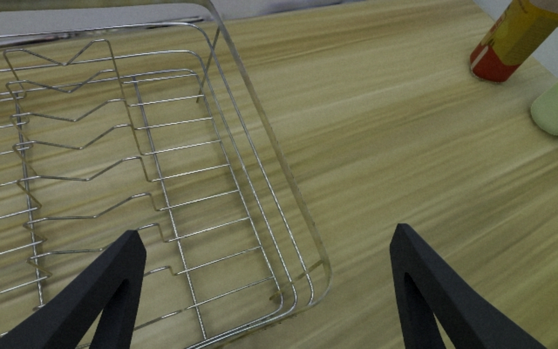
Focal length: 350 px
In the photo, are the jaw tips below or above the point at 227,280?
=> above
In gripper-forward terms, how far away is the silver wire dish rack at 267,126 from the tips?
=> 157 millimetres
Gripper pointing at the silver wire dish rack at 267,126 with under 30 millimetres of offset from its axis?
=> no
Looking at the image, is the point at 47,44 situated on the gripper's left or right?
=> left
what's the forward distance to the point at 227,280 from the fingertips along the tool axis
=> 91 millimetres
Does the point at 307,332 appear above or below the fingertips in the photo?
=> below
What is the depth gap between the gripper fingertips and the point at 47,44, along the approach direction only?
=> 344 millimetres
